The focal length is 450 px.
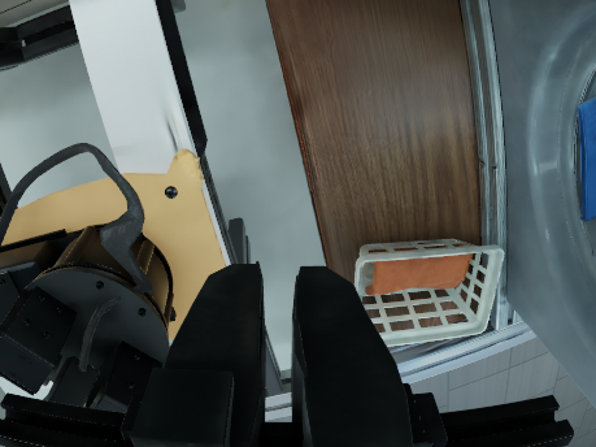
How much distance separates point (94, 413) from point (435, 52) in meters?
0.39

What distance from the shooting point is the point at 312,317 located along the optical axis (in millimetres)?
79

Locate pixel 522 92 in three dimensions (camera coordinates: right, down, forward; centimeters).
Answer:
(18.1, -10.1, 32.1)

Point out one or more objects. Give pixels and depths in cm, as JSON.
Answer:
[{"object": "white plastic basket", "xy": [413, 335], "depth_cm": 43.3}]

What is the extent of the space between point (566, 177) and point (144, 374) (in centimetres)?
34.9

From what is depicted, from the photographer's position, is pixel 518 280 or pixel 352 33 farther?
pixel 518 280

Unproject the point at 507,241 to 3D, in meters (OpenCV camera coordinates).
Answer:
(0.210, 0.021, 0.423)

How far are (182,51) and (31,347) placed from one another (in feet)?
0.64

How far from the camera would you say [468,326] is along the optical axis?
44.0cm

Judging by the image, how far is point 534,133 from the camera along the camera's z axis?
1.073 feet

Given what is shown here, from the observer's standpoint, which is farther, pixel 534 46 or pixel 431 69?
pixel 431 69

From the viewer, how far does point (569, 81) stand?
291mm

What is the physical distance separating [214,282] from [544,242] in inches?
13.68

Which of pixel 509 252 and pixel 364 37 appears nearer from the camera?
pixel 364 37

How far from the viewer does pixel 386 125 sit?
1.302ft

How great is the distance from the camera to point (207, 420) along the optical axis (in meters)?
0.06

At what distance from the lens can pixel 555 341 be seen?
359 millimetres

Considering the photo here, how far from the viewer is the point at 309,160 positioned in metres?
0.40
